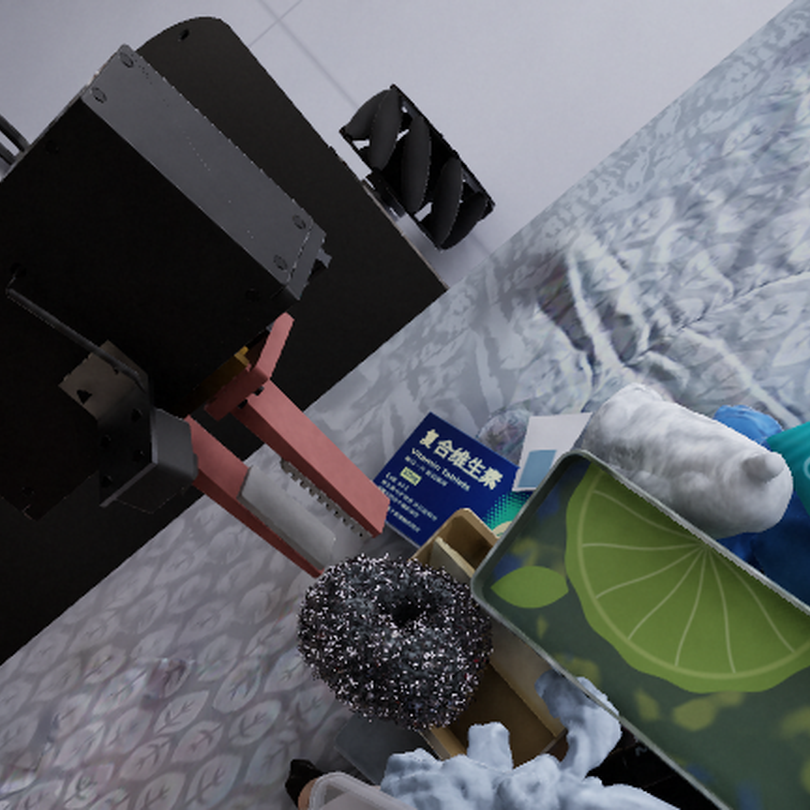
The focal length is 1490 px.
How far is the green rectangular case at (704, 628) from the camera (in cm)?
50.9
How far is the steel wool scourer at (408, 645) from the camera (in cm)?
55.5
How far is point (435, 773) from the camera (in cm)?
50.6
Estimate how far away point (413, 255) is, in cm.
92.1
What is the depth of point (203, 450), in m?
0.510
